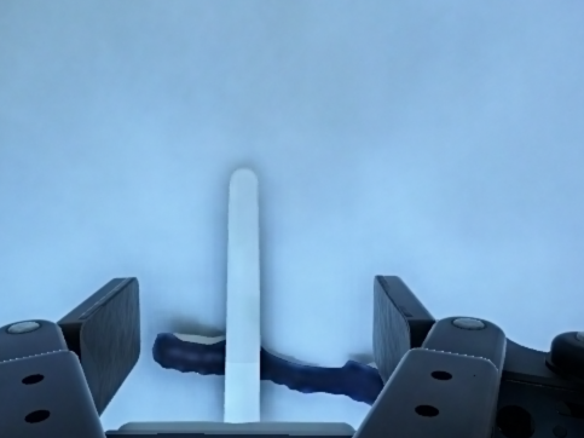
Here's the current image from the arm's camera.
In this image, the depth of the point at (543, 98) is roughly 173 mm.
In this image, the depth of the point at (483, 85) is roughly 171 mm.
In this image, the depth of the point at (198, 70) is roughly 166 mm.
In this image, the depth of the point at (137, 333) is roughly 134 mm.
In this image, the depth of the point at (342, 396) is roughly 183 mm.
